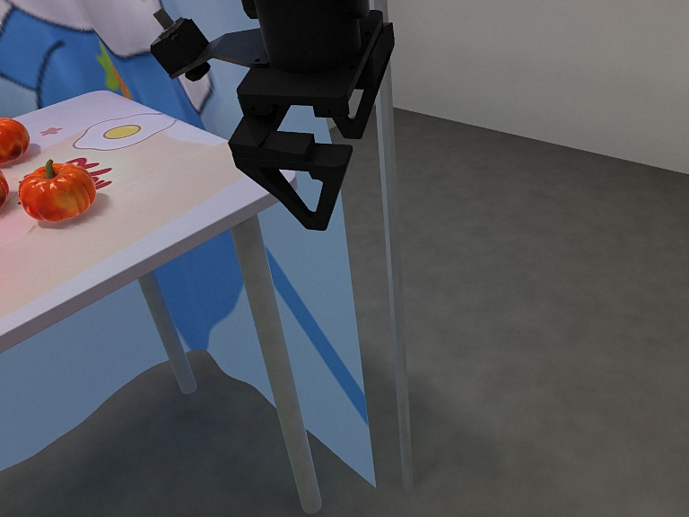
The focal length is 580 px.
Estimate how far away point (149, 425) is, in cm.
135.5
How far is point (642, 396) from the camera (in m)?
1.28
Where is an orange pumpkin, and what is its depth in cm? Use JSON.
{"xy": [51, 197], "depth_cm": 65.2}
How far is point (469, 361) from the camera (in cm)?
141.6
